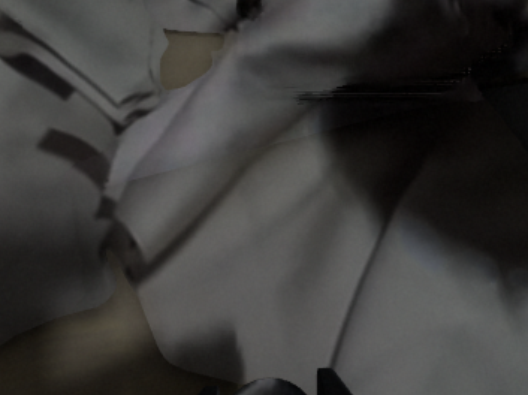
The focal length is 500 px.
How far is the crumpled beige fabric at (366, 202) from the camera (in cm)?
18.1
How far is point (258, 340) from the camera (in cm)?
16.0
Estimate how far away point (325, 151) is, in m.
0.190
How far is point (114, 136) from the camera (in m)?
0.194
